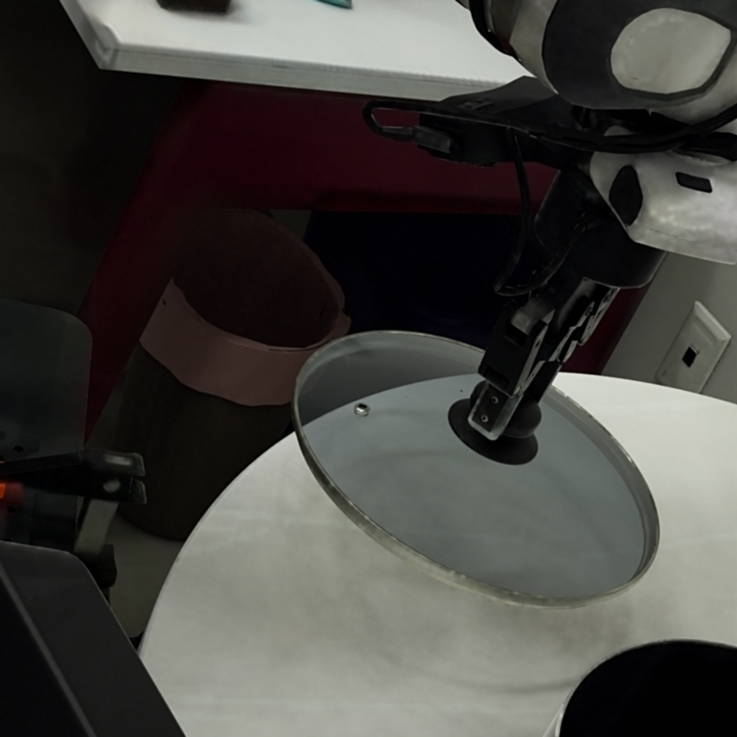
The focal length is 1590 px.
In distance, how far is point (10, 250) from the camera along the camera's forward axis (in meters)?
2.426

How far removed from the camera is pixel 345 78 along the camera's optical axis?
1.547m

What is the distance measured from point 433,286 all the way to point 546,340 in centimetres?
140.0

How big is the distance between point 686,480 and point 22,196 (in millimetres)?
1631

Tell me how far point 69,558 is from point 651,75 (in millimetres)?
472

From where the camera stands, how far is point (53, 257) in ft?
8.046

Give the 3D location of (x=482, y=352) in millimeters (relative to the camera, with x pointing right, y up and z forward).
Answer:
(78, 11, 1088)

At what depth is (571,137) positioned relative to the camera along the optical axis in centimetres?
79.8

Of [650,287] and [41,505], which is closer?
[41,505]

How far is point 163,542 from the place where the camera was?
6.705 feet

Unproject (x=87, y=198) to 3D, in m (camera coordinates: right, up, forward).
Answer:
(-0.464, 0.281, 2.620)

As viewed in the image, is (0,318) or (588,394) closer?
(0,318)

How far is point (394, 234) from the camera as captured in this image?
2.327 metres

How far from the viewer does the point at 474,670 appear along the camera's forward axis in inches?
36.87

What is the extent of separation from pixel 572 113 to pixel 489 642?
1.061 feet

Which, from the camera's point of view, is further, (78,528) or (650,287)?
(650,287)

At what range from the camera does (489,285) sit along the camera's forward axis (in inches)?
88.73

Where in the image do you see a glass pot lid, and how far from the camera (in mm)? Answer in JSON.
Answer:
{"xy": [485, 515], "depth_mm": 914}
